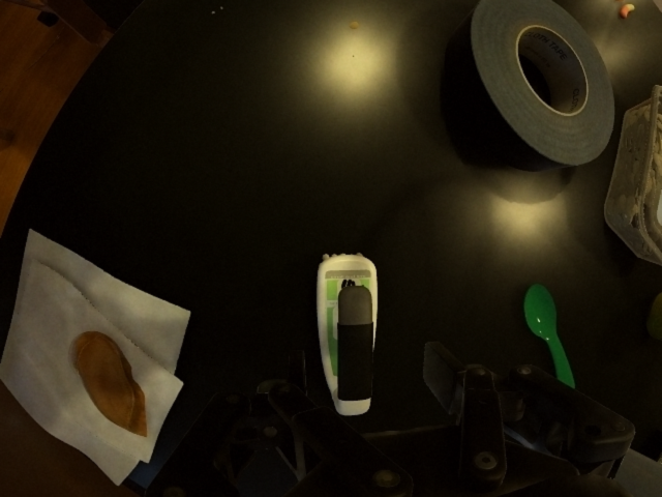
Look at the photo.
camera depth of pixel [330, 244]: 23.7 cm
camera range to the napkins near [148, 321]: 22.3 cm
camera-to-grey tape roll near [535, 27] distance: 18.6 cm
